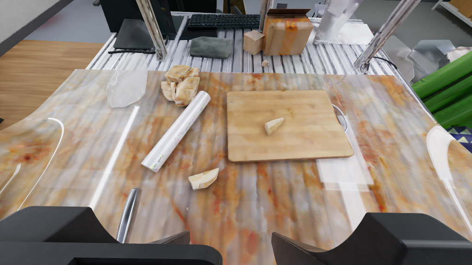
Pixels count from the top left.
1. Quick check: width of the light brown block located at (252, 40)?
about 3.1 in
2. Which is nearest the camera out of the shiny silver roll located at (162, 151) and the keyboard located at (225, 20)?
the shiny silver roll
3. What depth would a depth sensor at the camera report for the light brown block located at (252, 40)?
about 23.1 in
4. Range to the clear plastic bag located at (120, 89)?
about 18.1 in
